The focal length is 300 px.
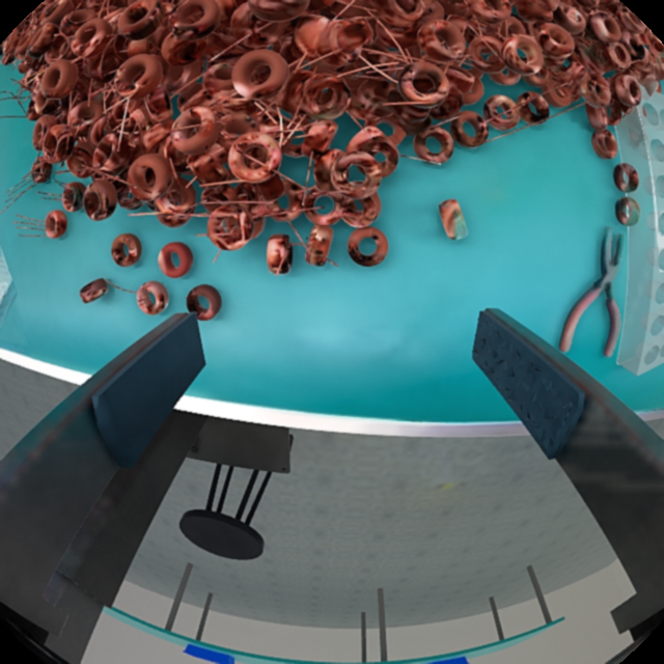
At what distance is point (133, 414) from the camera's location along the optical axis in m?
0.058

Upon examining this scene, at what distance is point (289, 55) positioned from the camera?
0.105 metres

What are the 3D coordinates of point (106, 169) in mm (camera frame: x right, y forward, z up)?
(-126, 118, 90)

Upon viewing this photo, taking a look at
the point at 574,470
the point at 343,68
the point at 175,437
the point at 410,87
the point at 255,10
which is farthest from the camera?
the point at 175,437

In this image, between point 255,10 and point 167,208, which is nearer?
point 255,10

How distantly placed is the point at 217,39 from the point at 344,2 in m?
0.073

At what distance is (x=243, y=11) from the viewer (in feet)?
0.241

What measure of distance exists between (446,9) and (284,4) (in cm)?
13.5

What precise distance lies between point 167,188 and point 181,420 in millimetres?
575

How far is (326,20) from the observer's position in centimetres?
8.8

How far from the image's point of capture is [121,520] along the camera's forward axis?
336 mm

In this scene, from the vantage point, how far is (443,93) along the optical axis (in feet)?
0.369

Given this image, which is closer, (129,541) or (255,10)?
(255,10)

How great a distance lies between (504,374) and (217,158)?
0.534ft

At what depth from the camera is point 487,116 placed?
15.1 cm

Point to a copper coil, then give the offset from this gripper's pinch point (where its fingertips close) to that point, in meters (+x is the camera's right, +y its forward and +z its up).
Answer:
[74, 204], offset (-0.217, 0.074, 0.108)

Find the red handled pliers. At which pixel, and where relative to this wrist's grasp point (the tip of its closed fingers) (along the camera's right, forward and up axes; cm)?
(566,335), offset (20.0, 10.8, -0.1)

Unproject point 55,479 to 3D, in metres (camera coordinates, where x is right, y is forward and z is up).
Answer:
(-0.049, 0.033, -0.026)

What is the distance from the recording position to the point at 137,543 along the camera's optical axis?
362 millimetres
